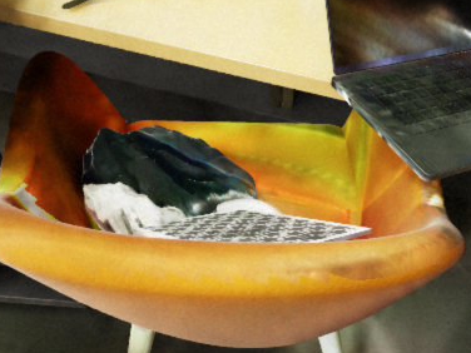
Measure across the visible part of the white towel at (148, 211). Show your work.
Physical size ≈ 14.8 cm
Edges: (85, 203), (185, 216)
Size in pixels = √((185 - 85)² + (216 - 203)²) = 101 px
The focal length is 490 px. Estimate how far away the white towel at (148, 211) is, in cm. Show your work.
Distance = focal length × physical size / size in pixels = 490 × 14.8 / 101 = 71.8 cm
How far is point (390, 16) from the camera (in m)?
0.649
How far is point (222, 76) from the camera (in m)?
1.446
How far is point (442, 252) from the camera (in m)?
0.446
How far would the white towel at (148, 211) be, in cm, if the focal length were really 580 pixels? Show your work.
Distance = focal length × physical size / size in pixels = 580 × 14.8 / 101 = 85.0 cm
